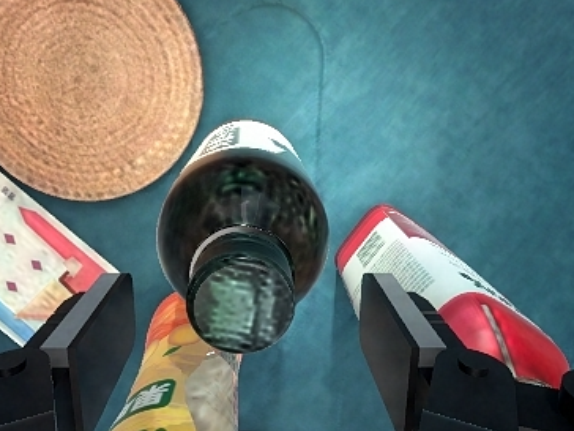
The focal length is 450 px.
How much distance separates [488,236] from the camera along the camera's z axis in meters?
0.33

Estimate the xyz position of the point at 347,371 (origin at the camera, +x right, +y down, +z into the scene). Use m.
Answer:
(0.045, 0.118, 0.354)

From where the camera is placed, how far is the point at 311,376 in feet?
1.16

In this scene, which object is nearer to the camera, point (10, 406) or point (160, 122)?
point (10, 406)

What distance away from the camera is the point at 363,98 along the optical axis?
29.5cm

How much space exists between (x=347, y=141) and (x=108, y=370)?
0.23m

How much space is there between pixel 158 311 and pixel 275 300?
0.677ft

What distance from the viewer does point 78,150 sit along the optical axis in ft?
0.93

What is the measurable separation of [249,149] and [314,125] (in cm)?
14.1

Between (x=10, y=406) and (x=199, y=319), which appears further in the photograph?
(x=199, y=319)

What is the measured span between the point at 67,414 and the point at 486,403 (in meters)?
0.07

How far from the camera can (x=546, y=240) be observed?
0.34 metres

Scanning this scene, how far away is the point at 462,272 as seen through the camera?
8.37 inches

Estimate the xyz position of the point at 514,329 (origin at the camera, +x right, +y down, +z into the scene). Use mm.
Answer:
(85, 42, 180)

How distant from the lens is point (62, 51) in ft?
0.86

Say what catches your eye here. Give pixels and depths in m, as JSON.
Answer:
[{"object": "round woven coaster", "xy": [108, 114], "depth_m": 0.277}, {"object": "dark brown bottle", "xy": [259, 188], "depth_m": 0.145}]

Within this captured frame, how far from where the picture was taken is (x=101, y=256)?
312 millimetres

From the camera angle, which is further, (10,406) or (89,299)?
(89,299)
